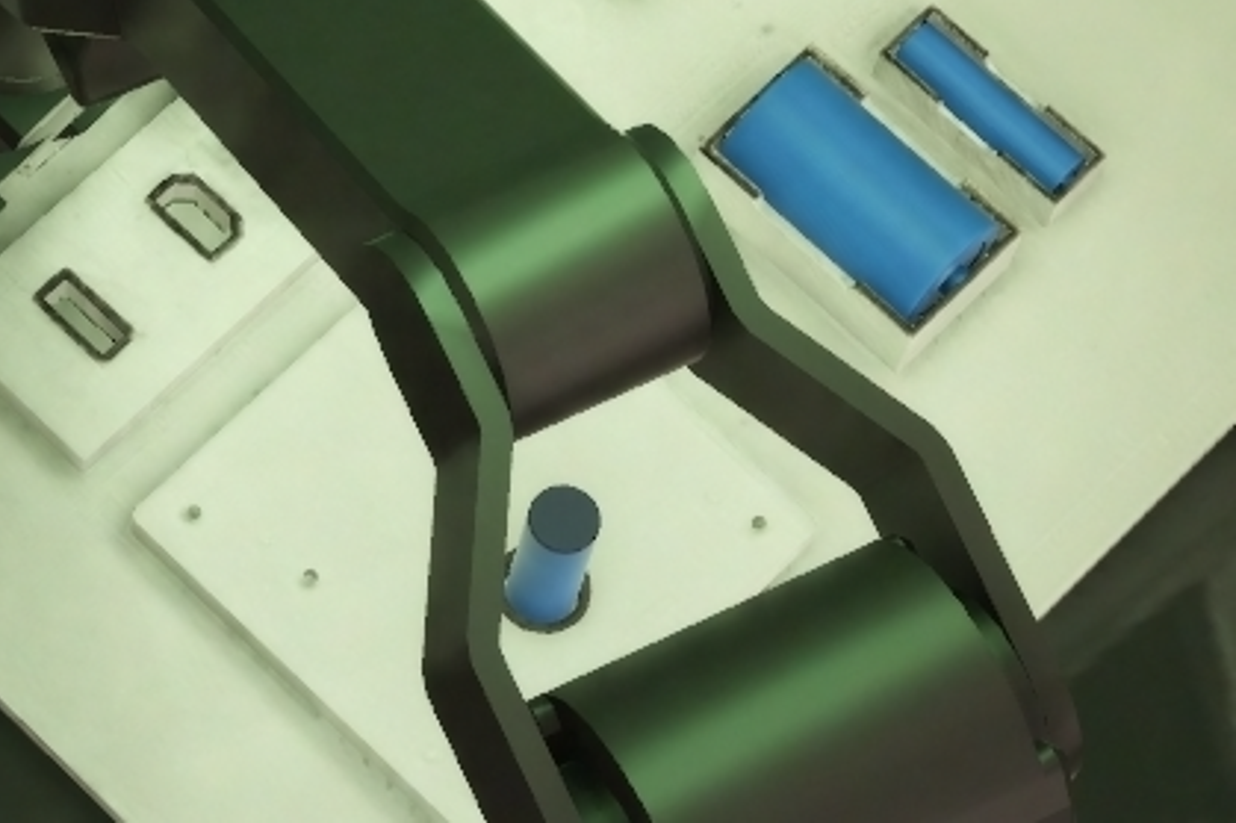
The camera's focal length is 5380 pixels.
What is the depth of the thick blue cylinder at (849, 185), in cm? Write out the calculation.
Actual size: about 6.2 cm
Edge pixels: (755, 102), (960, 282)
Size in the image = sqrt((960 - 755)^2 + (282 - 102)^2) = 273 px
Depth = focal length * actual size / size in the image = 5380 * 6.2 / 273 = 122.2 cm
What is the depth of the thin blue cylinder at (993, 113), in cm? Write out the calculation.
Actual size: about 5.1 cm
Edge pixels: (907, 38), (1070, 181)
Size in the image = sqrt((1070 - 907)^2 + (181 - 38)^2) = 217 px
Depth = focal length * actual size / size in the image = 5380 * 5.1 / 217 = 126.4 cm
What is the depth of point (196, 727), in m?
1.193
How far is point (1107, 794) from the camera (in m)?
1.199
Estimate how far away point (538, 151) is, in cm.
83.2
